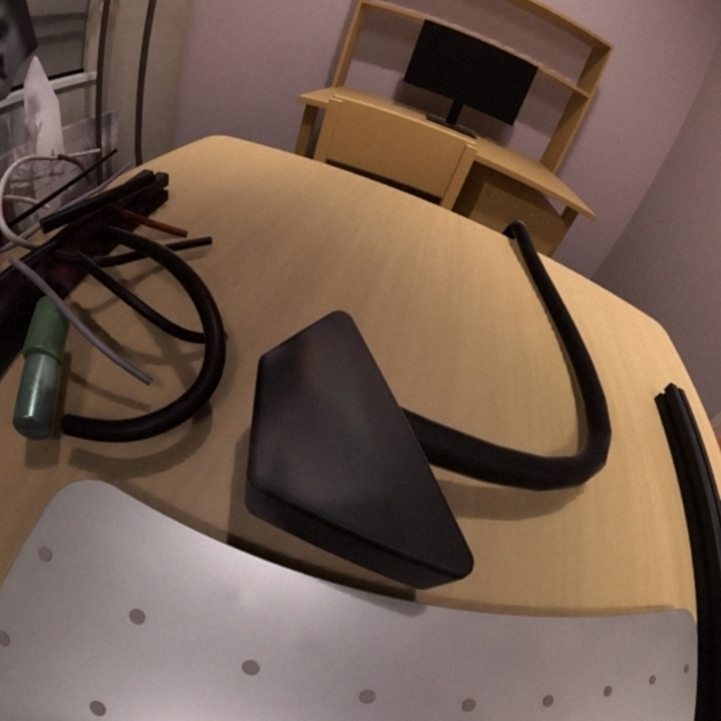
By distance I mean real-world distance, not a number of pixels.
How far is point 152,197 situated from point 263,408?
218 mm

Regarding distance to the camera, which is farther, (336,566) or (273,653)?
(336,566)

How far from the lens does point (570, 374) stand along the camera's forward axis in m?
0.26

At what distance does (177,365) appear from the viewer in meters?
0.17

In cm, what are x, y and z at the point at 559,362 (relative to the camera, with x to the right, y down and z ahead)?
(15.9, 0.4, 26.7)

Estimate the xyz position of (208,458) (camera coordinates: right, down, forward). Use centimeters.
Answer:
(-6.4, 4.2, 14.4)

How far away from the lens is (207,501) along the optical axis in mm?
132

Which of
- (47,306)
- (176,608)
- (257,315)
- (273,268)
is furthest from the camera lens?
(273,268)

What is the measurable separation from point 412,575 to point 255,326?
0.15 m

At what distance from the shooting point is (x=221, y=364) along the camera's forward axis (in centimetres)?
13.6

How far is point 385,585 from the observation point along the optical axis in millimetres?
130

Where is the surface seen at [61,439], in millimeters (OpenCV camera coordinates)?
(-130, 38, 122)

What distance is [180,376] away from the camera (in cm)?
16.4

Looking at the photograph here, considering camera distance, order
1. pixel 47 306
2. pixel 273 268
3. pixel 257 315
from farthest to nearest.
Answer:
pixel 273 268 > pixel 257 315 > pixel 47 306

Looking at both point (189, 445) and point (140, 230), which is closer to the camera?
point (189, 445)

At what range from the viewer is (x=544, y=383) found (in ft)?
0.80

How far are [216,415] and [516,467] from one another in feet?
0.44

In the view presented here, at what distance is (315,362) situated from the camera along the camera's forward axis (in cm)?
13.3

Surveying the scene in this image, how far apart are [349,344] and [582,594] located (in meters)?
0.18

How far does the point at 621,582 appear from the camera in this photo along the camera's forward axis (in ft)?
0.49

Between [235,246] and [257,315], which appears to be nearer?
[257,315]

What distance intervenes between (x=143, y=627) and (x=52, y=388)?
0.10 m

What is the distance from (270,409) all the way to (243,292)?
0.12 meters
